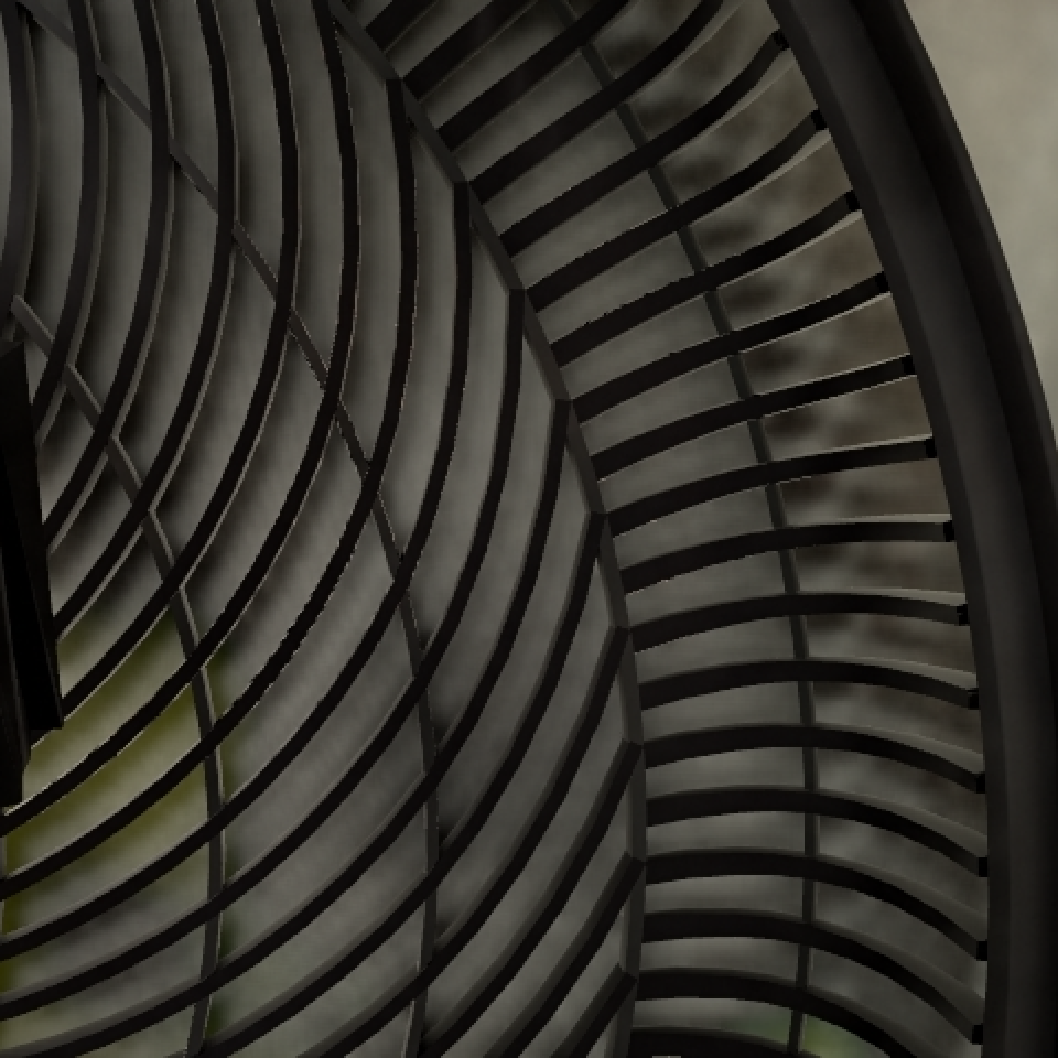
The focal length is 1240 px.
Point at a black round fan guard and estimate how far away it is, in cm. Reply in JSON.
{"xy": [1052, 836], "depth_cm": 16.3}
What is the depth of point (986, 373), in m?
0.160
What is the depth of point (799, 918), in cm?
20.4
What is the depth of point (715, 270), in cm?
19.5
